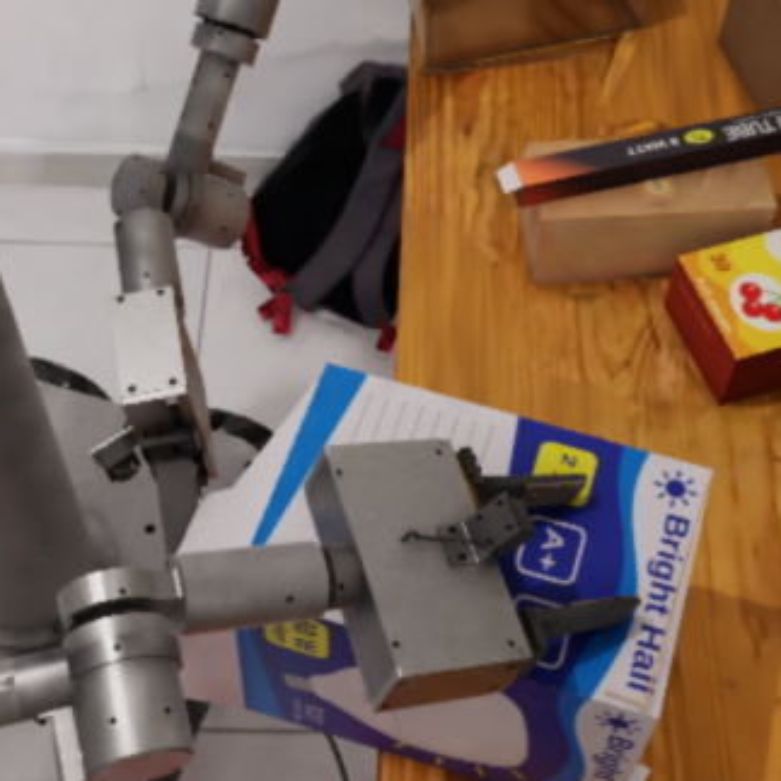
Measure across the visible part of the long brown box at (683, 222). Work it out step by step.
True size ≈ 21.4 cm
Edges: (524, 255), (776, 204)
Size in pixels = √((776 − 524)² + (255 − 204)²) = 257 px
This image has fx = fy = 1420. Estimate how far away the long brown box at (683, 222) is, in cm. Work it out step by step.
Distance from the camera = focal length × true size / size in pixels = 1420 × 21.4 / 257 = 118.2 cm
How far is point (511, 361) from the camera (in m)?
1.190
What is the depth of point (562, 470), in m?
0.921
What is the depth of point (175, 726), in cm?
68.7
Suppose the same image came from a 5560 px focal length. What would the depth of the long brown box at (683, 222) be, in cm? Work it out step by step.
Distance from the camera = focal length × true size / size in pixels = 5560 × 21.4 / 257 = 463.0 cm
